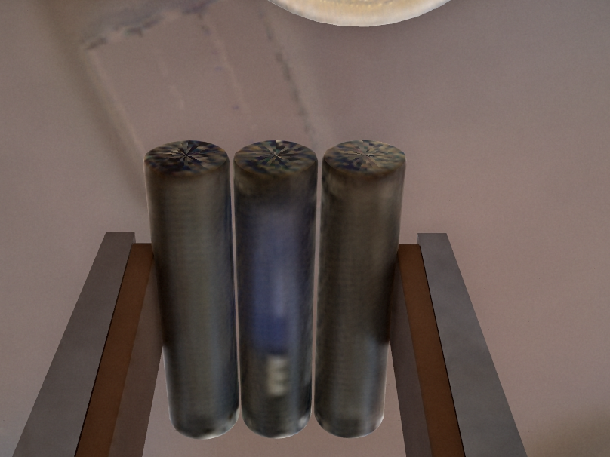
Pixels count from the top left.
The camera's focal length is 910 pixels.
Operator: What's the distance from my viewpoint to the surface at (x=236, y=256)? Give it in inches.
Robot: Somewhere near 5 in.
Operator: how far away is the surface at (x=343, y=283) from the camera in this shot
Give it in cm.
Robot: It's about 11 cm away.
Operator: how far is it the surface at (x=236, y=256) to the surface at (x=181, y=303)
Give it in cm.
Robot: Straight line: 1 cm.
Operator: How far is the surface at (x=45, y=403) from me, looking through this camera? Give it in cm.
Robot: Its depth is about 9 cm.
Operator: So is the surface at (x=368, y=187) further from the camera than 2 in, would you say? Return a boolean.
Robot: True
